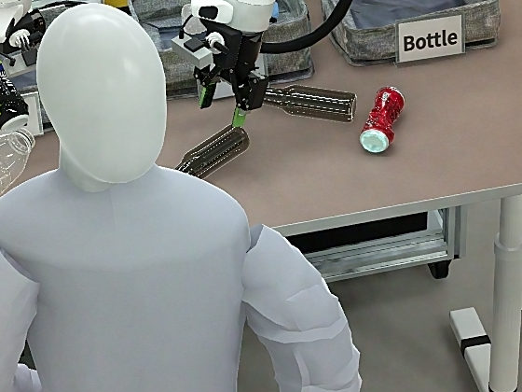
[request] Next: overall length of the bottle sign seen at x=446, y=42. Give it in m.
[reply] 0.13
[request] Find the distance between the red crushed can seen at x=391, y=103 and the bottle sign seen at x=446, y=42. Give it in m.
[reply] 0.20
